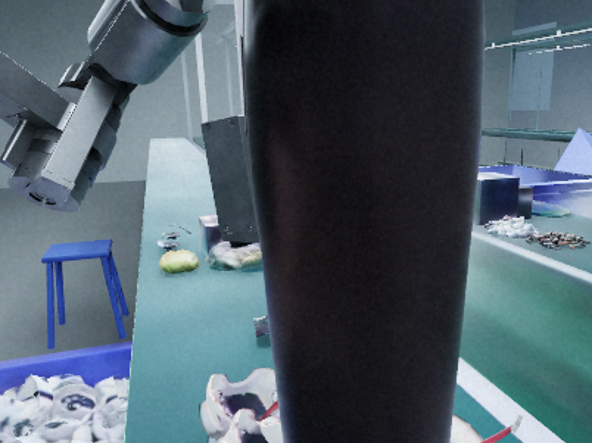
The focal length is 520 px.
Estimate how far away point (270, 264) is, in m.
0.094
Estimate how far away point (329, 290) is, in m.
0.086
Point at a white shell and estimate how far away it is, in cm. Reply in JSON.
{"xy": [19, 395], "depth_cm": 92.0}
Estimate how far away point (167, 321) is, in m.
0.901
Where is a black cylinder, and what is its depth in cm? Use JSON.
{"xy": [396, 6], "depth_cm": 7.3}
